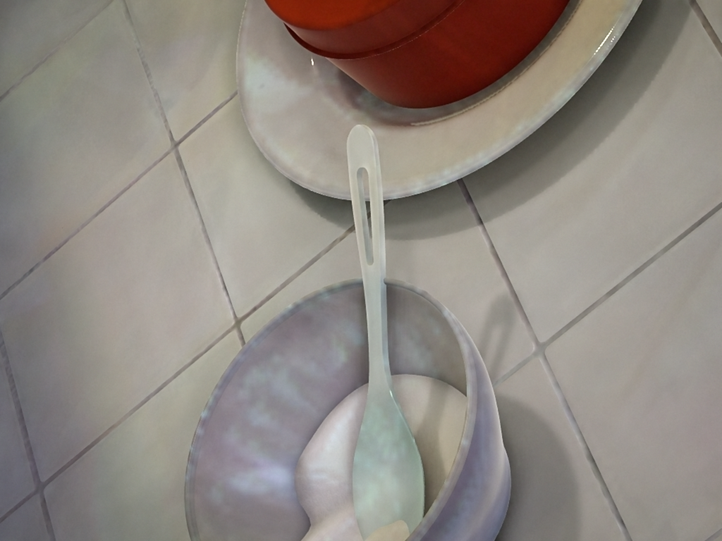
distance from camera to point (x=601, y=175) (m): 0.958
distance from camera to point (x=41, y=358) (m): 1.120
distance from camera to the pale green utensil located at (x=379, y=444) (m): 0.921
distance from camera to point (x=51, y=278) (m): 1.140
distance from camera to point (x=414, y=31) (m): 0.975
